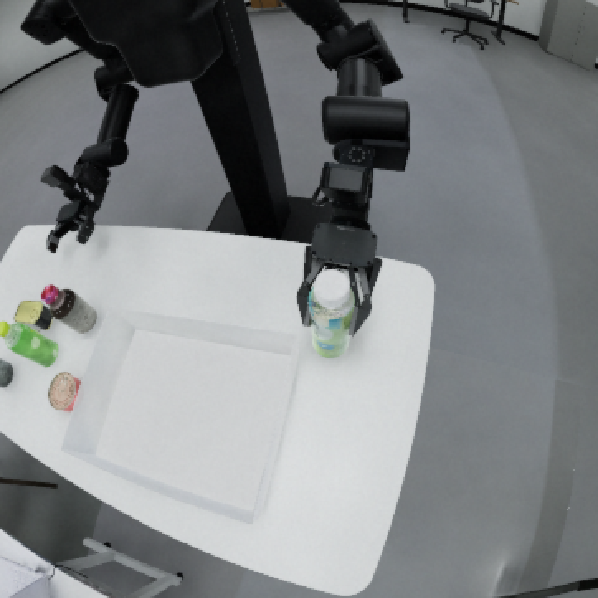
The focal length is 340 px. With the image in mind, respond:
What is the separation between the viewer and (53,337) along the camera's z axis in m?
0.611

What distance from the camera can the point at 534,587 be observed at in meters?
0.785

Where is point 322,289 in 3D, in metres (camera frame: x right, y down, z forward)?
(0.026, -0.010, 0.371)

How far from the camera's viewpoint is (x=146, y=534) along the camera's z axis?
102.8cm

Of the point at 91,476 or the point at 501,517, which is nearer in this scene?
the point at 91,476

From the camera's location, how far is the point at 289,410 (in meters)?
0.503

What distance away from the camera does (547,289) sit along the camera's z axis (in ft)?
4.699

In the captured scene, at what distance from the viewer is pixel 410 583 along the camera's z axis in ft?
2.908

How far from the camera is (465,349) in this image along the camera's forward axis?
1325 millimetres

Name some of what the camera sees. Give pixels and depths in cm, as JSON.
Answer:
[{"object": "green bottle", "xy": [35, 352], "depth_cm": 52.3}, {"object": "white bin", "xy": [225, 433], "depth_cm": 48.8}, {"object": "white capped bottle", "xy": [334, 324], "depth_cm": 40.2}, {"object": "dark bottle", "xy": [61, 308], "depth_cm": 52.3}]

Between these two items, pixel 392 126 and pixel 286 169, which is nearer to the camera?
pixel 392 126

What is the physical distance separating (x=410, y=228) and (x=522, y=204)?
0.838 m

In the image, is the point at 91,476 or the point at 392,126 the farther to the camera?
the point at 91,476

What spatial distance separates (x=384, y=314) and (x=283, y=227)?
0.912m

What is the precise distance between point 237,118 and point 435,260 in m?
1.110

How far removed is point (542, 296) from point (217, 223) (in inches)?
63.88

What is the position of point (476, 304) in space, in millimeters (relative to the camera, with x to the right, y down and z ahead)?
(820, 3, 1421)

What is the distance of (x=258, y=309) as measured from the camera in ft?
1.946
